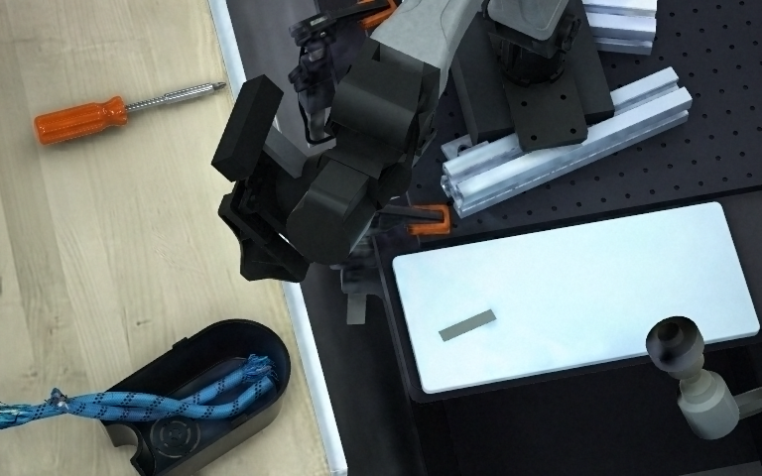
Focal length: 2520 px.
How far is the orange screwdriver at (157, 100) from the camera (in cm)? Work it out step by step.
Physical size ≈ 19.2 cm
Endpoints: (34, 132), (225, 84)
Size in the image = √((225 - 34)² + (132 - 84)²) = 197 px
Distance = focal length · physical size / size in the image = 2520 · 19.2 / 197 = 245.6 cm
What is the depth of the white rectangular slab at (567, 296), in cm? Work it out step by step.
Physical size ≈ 33.9 cm
Endpoints: (406, 326), (740, 266)
Size in the image = √((740 - 406)² + (326 - 266)²) = 339 px
Distance = focal length · physical size / size in the image = 2520 · 33.9 / 339 = 252.0 cm
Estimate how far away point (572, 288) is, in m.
2.472
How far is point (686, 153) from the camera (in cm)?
254.8
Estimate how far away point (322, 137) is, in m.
2.776
